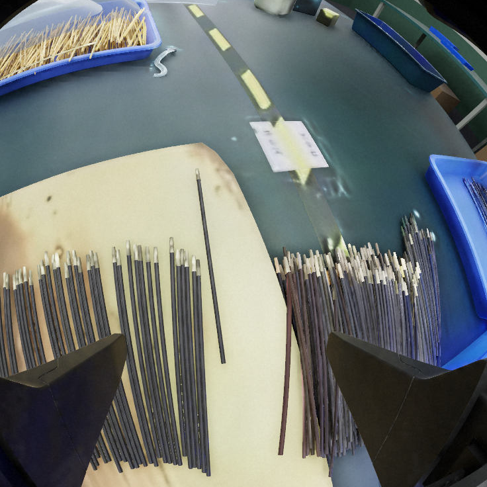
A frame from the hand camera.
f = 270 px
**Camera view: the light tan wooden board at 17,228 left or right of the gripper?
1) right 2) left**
2

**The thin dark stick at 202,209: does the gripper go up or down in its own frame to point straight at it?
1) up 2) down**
1

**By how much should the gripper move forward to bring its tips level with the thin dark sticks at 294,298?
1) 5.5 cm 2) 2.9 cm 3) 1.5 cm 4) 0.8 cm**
1

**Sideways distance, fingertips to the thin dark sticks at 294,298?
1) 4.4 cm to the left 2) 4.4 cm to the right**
2

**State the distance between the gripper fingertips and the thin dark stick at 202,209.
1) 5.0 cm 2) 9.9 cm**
2

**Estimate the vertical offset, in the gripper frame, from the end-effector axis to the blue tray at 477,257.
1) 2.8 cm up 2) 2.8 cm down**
1

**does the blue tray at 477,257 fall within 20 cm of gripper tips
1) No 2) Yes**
1

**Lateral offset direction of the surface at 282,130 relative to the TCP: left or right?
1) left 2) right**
2

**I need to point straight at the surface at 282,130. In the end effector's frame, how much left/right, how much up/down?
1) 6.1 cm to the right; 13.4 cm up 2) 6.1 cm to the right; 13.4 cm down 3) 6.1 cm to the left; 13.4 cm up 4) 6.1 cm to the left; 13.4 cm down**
1

